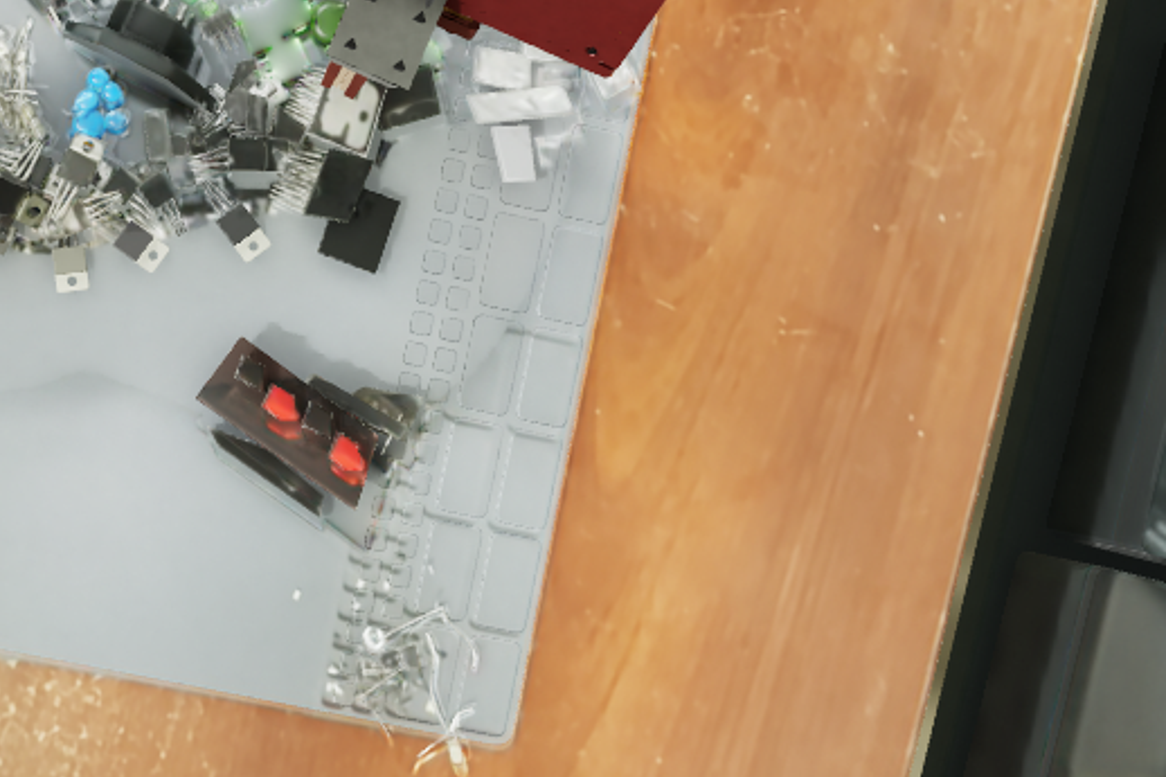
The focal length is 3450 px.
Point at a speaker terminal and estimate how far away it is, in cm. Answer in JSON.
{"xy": [296, 411], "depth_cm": 112.2}
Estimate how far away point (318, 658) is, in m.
1.138
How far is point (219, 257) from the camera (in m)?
1.141
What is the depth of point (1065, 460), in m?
1.339
